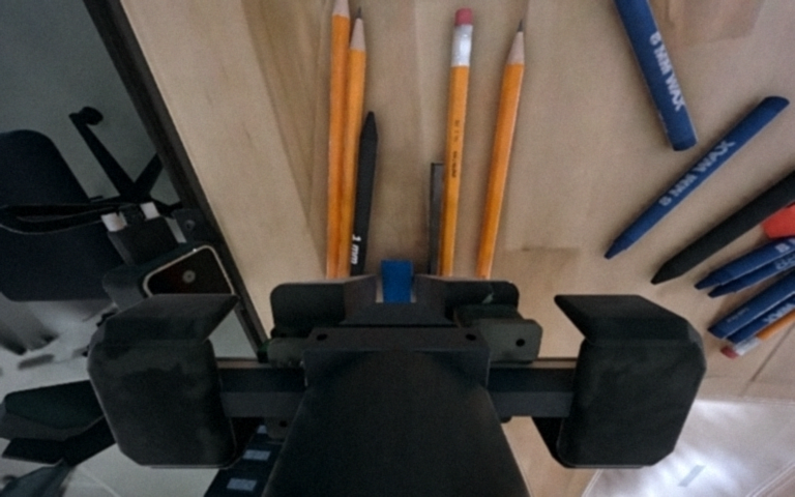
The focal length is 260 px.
[request] So is the point at [282, 273] left of the fingers, or right of them?
[reply] left
[request] Is the closest approach of the TCP's axis to the point at [281, 259] within 2 in? Yes or no?
[reply] No
[request] What is the lateral distance, with direction, from the gripper tips to the point at [548, 480]? In inches, please. Leave out the unit. Use signs: + is right.
[reply] 6.2
[request] What's the approach-axis offset to the point at [548, 480] from the fingertips? In inches, please. Leave out the unit.
[reply] 1.1
